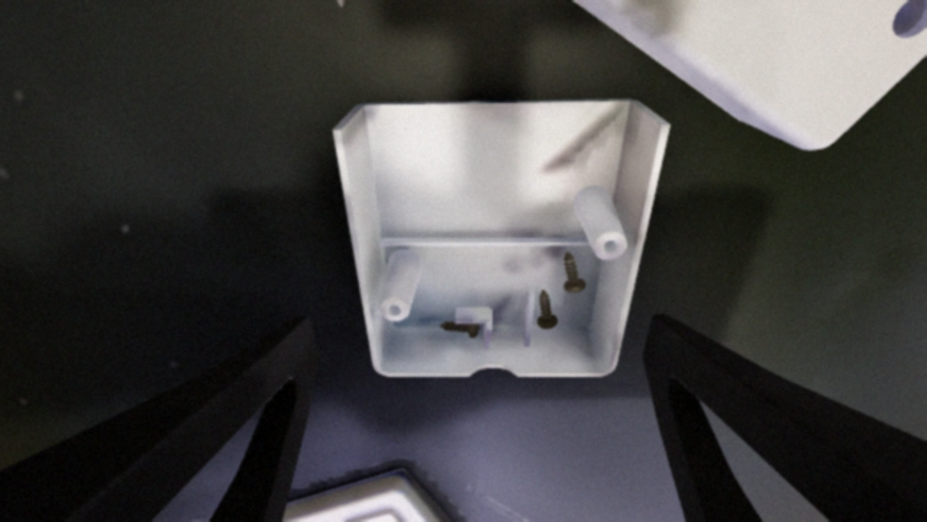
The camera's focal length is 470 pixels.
* **closest to claw, the small white open box near x=504, y=203 or the spot at x=755, y=195:** The small white open box near x=504, y=203.
* **the spot at x=674, y=306 side relative to gripper (left/right):** Right.
* **forward distance from the gripper tips along the gripper's pointing direction to the spot at x=171, y=180:** 15 mm.
* **the spot at x=171, y=180 horizontal offset from tool tip:** Left: 72 mm.
* **the spot at x=674, y=306 forward distance from tips along the gripper's pointing direction:** 14 mm.
